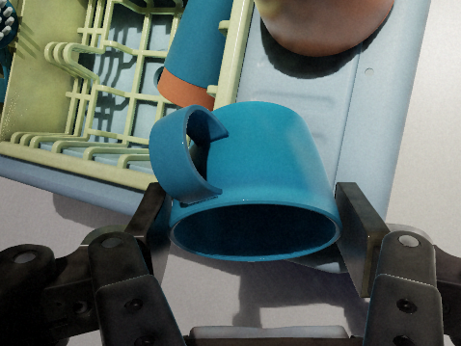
the yellow green dish rack located at (x=52, y=41) vertical offset from gripper line, gripper frame (inches) = 2 up
the yellow green dish rack located at (x=52, y=41) forward offset from the gripper tips along the gripper's pointing direction (inches) = 6
side offset from the gripper to the yellow green dish rack located at (x=52, y=41) (inches) = 5 left
